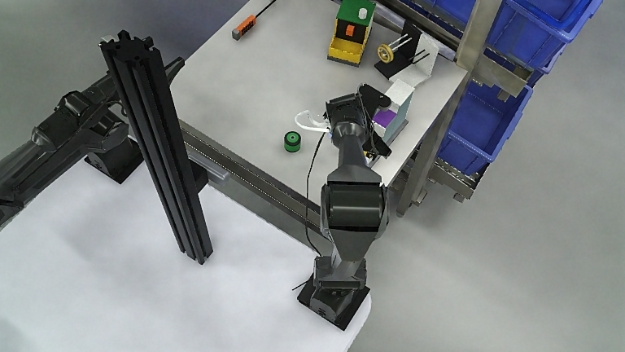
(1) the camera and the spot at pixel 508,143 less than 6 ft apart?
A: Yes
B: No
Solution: B
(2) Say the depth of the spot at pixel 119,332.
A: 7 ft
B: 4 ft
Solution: B
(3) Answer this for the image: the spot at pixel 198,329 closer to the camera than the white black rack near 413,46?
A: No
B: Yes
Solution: B
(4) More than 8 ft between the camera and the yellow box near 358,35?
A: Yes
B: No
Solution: B
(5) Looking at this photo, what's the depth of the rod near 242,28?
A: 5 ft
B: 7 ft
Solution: A
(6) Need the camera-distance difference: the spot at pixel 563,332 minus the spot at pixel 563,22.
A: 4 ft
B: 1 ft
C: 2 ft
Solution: C
